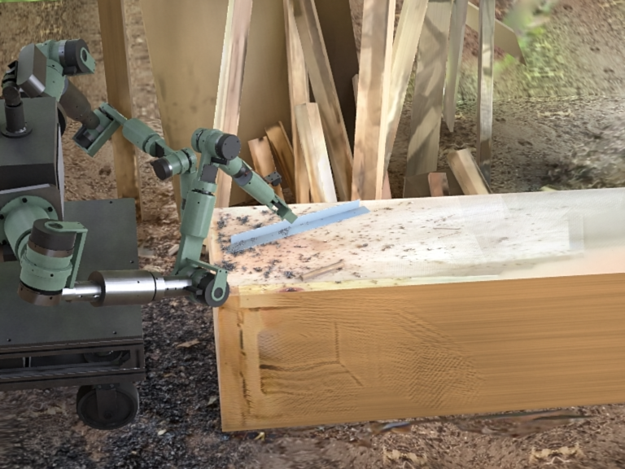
Is the spot at (543, 374) nearer the camera than the long brown plank at (332, 130), or is it the reverse?
[a] the spot at (543, 374) [b] the long brown plank at (332, 130)
[a] the spot at (543, 374)
how far is the pale wooden plank at (308, 121) from the blue-grey angle strip at (334, 216) in real life
[a] 0.8 ft [b] 3.3 ft [c] 1.3 ft [d] 2.1 ft
[d] 2.1 ft
What's the range from the camera to the pale wooden plank at (308, 121)?
[a] 12.0 ft [b] 23.3 ft
[a] 12.0 ft
The blue-grey angle strip at (334, 216) is how far from the camera?
[a] 10.2 ft [b] 18.3 ft [c] 3.2 ft [d] 5.7 ft
[a] 10.2 ft
how far away is the spot at (586, 404) from the camera in this shot
[a] 5.7 ft [b] 3.1 ft [c] 1.7 ft [d] 10.4 ft
[d] 10.4 ft
